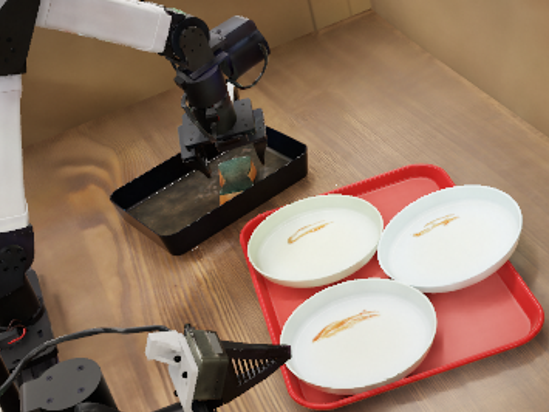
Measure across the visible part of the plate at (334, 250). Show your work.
Physical size ≈ 18.3 cm
Edges: (251, 263), (381, 219)
Apparent size = √((381 − 251)² + (263 − 219)²) = 137 px
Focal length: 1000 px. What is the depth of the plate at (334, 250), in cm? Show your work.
Depth = focal length × physical size / apparent size = 1000 × 18.3 / 137 = 133.6 cm
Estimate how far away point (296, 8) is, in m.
1.88
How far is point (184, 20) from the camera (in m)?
1.27
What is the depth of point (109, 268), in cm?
143.8
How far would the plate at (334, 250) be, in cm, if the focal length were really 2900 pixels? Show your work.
Depth = focal length × physical size / apparent size = 2900 × 18.3 / 137 = 387.4 cm
